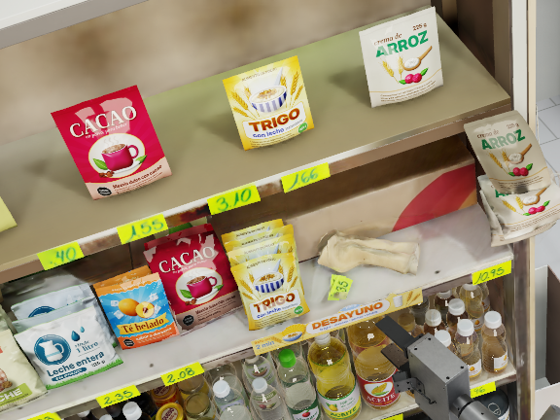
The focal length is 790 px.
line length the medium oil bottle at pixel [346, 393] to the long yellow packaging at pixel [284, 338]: 0.24 m
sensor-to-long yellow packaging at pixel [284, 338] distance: 1.34 m
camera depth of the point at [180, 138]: 1.22 m
